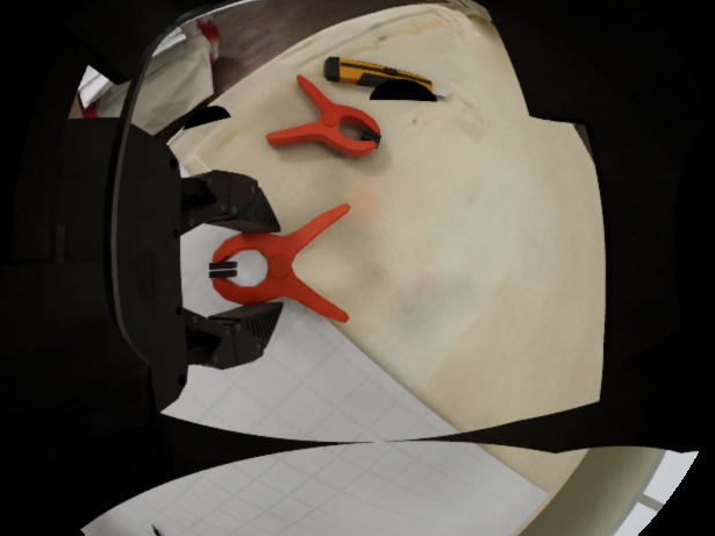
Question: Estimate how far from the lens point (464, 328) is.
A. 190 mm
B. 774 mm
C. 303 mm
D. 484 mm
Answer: C. 303 mm

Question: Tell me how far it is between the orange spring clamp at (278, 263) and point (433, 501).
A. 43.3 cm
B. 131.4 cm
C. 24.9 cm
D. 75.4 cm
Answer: A. 43.3 cm

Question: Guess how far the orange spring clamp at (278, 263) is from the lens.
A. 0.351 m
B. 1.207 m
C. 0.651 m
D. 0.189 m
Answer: D. 0.189 m

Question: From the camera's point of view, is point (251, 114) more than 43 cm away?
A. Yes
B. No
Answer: B. No

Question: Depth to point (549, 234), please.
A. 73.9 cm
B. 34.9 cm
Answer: B. 34.9 cm

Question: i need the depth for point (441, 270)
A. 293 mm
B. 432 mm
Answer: A. 293 mm

